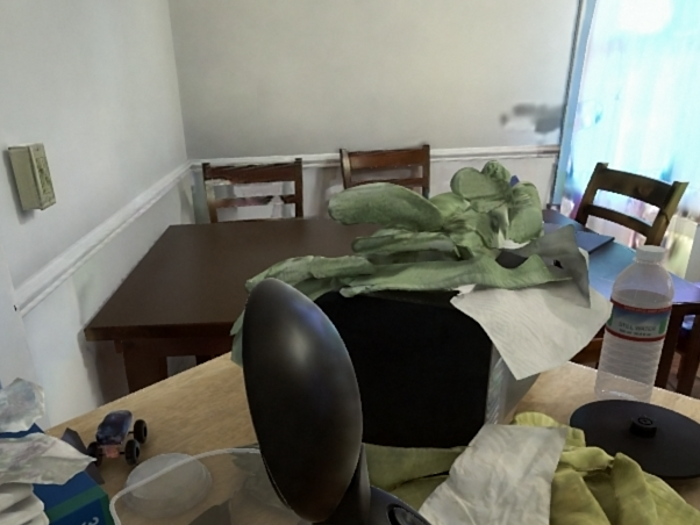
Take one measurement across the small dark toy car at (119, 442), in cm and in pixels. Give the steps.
Physical size ~ 5.2 cm
Opposite edges: (97, 431), (139, 452)
Size in pixels = sqrt((139 - 97)**2 + (452 - 431)**2) = 47 px
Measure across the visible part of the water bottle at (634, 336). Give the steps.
Physical size ~ 16.8 cm
Opposite edges: (624, 399), (648, 260)
Size in pixels = sqrt((648 - 624)**2 + (399 - 260)**2) = 141 px
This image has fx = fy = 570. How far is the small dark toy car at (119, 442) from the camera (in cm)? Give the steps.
Distance = focal length * physical size / size in pixels = 570 * 5.2 / 47 = 63.1 cm
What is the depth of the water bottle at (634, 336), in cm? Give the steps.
Distance = focal length * physical size / size in pixels = 570 * 16.8 / 141 = 67.9 cm
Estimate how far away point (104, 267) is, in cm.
156.9
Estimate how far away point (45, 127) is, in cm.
125.3
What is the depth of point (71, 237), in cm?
136.8
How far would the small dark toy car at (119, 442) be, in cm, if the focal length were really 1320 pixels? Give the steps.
Distance = focal length * physical size / size in pixels = 1320 * 5.2 / 47 = 146.0 cm
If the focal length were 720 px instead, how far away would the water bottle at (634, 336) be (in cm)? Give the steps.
Distance = focal length * physical size / size in pixels = 720 * 16.8 / 141 = 85.8 cm
